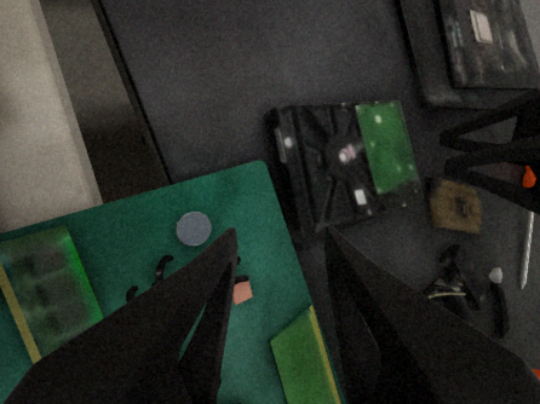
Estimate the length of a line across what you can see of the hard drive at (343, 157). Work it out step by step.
Physical size ≈ 10.0 cm
Opposite edges: (331, 104), (358, 223)
Size in the image = sqrt((358 - 331)^2 + (223 - 104)^2) = 122 px
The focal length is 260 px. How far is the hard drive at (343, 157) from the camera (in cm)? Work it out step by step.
Distance from the camera = focal length * physical size / size in the image = 260 * 10.0 / 122 = 21.3 cm
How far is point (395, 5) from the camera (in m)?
0.31
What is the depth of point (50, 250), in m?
0.12
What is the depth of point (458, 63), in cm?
33.3
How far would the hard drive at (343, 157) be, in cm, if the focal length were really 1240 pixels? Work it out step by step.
Distance from the camera = focal length * physical size / size in the image = 1240 * 10.0 / 122 = 101.6 cm
